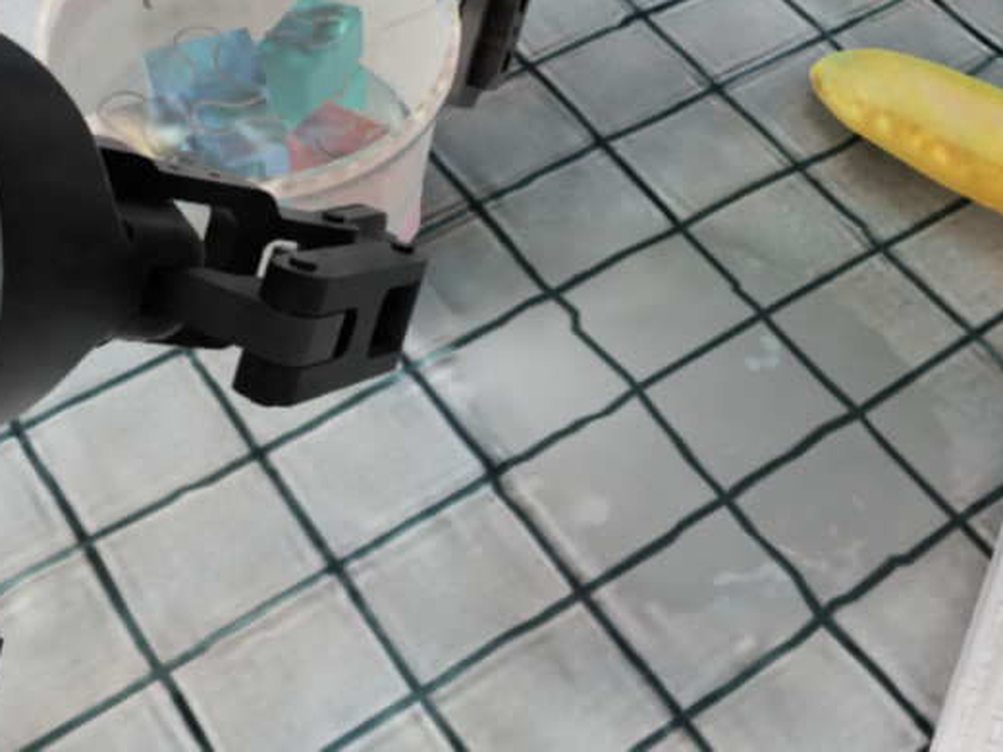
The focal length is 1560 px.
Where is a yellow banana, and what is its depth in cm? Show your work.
Pixel: (992, 137)
Endpoints: (943, 184), (981, 81)
Apparent size = √((981 - 943)² + (184 - 81)²) = 110 px
Real size ≈ 3.3 cm
Distance = focal length × real size / apparent size = 1560 × 3.3 / 110 = 46.8 cm
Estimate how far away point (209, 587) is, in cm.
38.0
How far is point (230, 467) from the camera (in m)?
0.401
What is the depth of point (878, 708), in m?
0.376
